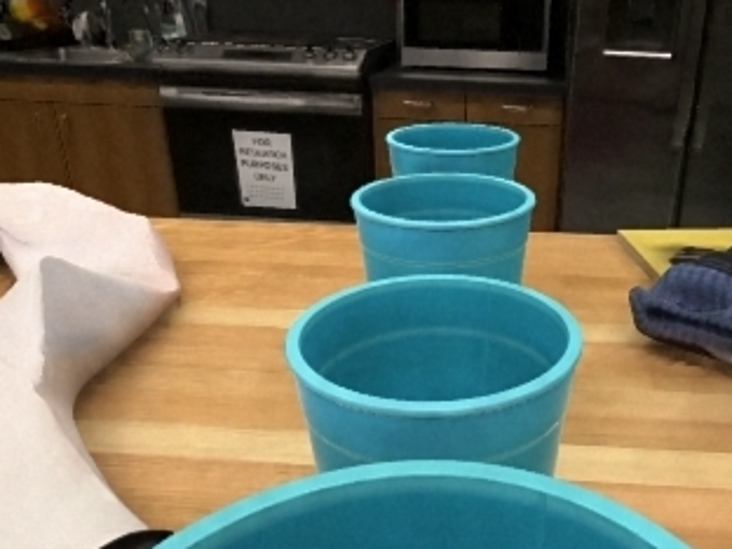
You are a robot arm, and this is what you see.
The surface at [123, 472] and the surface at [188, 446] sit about 0.029 m from each other.
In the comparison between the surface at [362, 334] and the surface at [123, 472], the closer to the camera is the surface at [362, 334].
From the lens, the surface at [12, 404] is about 0.315 m away.
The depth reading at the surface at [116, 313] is 0.414 m.
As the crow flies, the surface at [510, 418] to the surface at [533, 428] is 0.009 m.
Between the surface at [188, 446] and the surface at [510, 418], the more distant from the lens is the surface at [188, 446].
